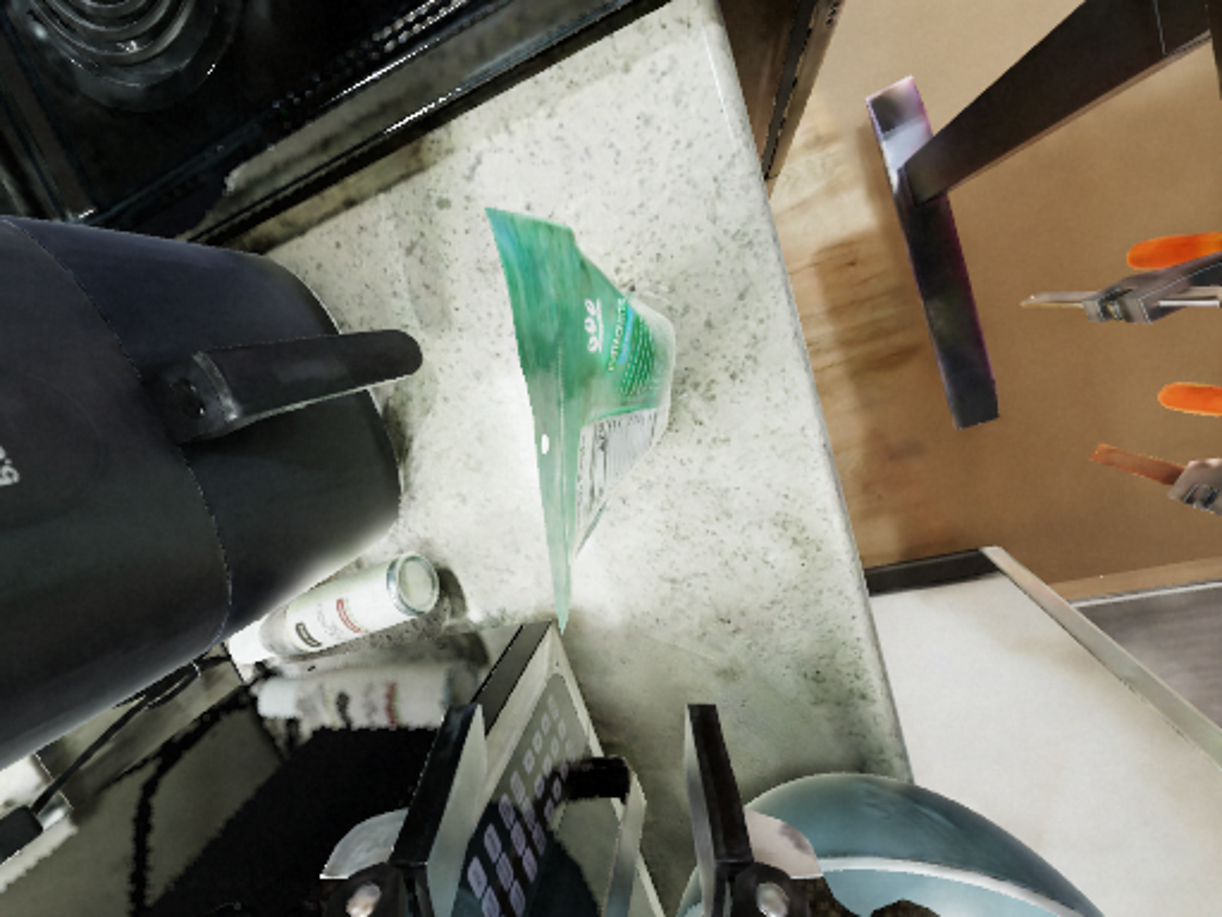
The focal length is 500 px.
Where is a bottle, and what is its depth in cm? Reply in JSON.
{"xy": [397, 593], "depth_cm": 38.1}
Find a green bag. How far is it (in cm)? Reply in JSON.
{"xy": [590, 335], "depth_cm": 20.4}
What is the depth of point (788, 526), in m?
0.353
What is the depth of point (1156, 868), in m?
0.530
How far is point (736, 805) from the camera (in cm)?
9.5
